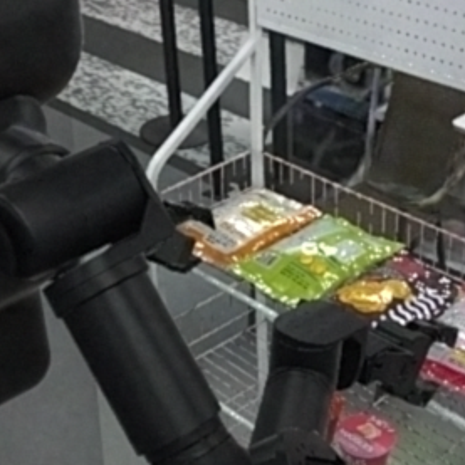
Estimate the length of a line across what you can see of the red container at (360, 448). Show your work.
Actual size ≈ 7.9 cm
Opposite edges: (339, 448), (390, 448)
Size in the image = 390 - 339 = 51 px
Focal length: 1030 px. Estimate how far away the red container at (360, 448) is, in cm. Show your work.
Depth = focal length · actual size / size in the image = 1030 · 7.9 / 51 = 159.5 cm
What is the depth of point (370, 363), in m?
1.174
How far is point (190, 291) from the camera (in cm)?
320.7
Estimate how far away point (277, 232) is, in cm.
173.6
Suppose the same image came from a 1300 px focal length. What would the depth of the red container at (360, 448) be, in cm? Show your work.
Depth = focal length · actual size / size in the image = 1300 · 7.9 / 51 = 201.4 cm
